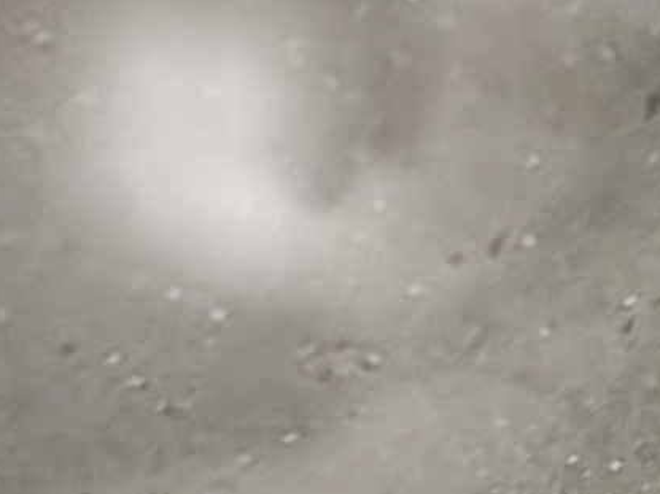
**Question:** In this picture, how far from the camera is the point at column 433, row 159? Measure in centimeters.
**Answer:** 20.8 cm.

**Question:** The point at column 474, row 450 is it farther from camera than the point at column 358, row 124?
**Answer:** Yep.

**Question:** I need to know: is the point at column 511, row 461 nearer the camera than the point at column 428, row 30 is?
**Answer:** Nope.

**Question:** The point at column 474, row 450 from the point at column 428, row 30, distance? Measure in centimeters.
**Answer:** 9.7 cm.

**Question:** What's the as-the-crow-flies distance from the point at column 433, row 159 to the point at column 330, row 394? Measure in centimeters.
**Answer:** 5.6 cm.

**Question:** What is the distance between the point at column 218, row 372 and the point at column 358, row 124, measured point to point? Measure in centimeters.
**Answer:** 5.9 cm.

